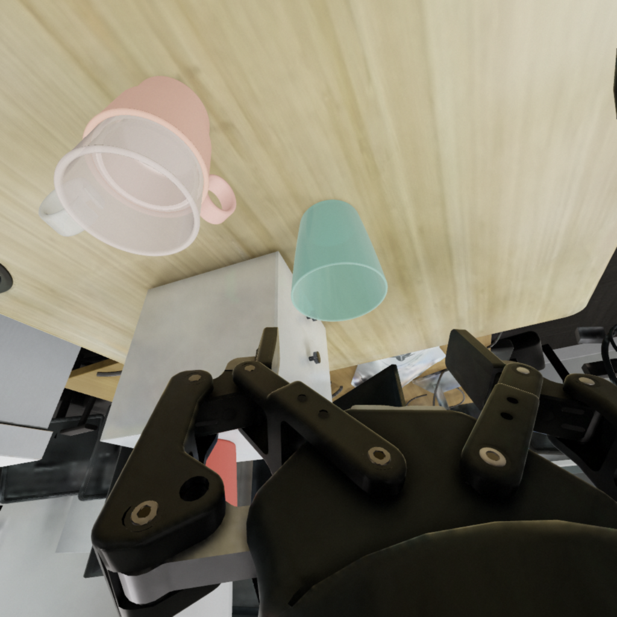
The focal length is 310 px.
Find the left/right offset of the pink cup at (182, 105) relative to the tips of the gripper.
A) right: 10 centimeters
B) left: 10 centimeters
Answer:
B
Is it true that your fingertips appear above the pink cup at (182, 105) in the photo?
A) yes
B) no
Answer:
B
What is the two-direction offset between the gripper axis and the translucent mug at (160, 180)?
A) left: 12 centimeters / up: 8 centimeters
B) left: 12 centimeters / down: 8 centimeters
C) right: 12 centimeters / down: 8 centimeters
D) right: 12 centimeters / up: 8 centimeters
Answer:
A
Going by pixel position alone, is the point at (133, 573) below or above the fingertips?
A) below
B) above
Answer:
A
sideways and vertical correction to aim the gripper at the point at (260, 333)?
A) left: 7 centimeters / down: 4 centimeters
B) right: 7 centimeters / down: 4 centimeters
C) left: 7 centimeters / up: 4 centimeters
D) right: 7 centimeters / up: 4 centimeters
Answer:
A
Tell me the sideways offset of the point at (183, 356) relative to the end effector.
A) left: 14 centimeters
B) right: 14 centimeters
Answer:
A
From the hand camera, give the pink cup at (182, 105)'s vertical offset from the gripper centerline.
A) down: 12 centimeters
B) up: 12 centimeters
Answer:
B
